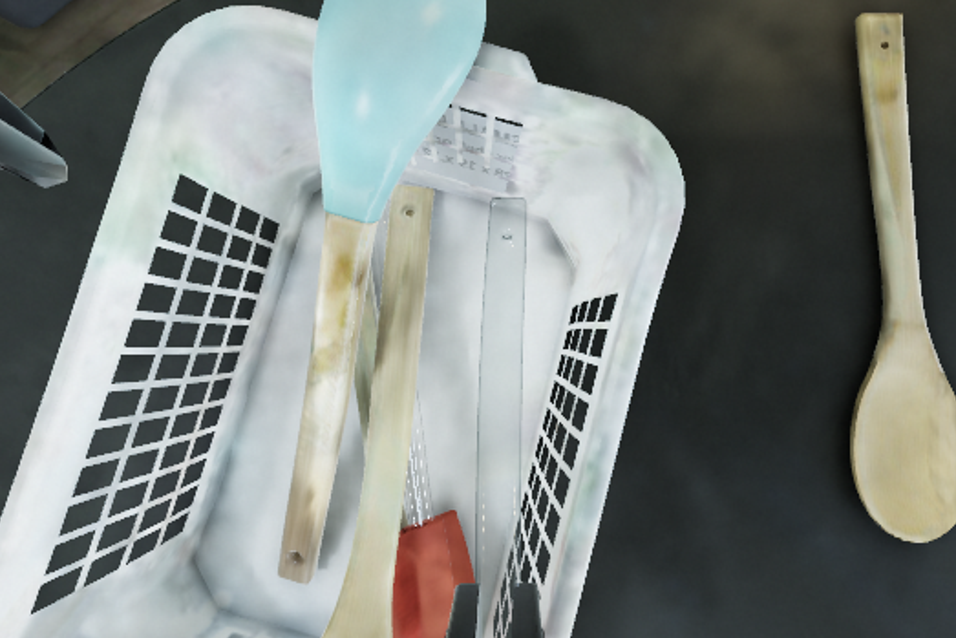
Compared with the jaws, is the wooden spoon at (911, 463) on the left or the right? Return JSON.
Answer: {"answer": "right"}
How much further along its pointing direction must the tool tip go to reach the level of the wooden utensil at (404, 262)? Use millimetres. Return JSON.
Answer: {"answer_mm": 109}
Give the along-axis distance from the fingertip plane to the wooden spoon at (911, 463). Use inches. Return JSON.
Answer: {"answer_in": 5.5}
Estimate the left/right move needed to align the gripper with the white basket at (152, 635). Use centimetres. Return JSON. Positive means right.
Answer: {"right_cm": -16.1}
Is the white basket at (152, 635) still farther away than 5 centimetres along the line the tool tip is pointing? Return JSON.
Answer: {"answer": true}
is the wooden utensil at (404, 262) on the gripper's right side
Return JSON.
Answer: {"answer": false}
